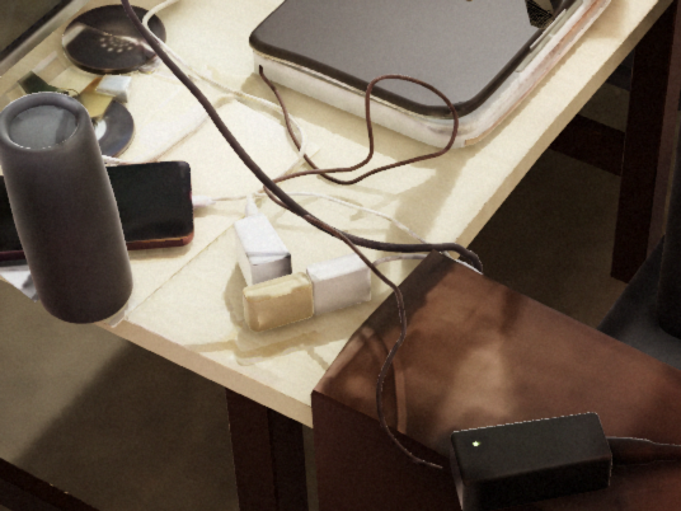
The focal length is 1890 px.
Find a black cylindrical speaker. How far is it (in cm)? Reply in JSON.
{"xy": [46, 146], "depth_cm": 118.6}
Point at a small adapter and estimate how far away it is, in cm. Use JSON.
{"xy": [273, 306], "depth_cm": 128.9}
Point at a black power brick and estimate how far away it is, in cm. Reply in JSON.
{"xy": [482, 467], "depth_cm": 114.1}
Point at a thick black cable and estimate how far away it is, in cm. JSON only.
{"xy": [148, 38], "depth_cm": 125.3}
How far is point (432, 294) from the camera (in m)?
1.279
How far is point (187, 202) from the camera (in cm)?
137.3
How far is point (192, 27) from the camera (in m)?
1.530
